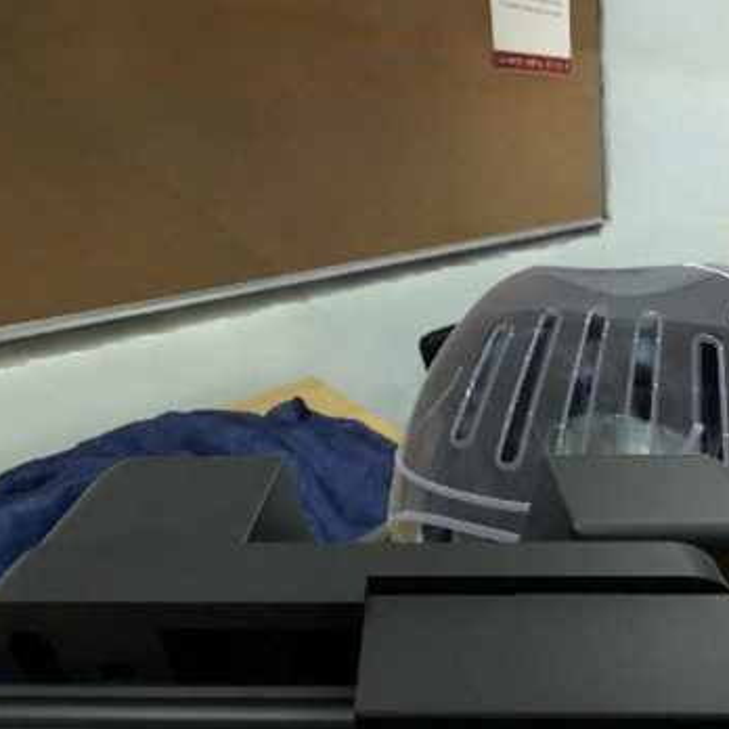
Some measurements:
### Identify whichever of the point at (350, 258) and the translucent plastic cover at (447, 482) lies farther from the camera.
The point at (350, 258)

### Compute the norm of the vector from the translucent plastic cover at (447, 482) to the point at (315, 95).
83.2 cm

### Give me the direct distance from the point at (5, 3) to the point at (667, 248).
175.3 cm

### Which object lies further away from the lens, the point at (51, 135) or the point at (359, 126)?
The point at (359, 126)

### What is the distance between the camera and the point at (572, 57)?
102.4 cm

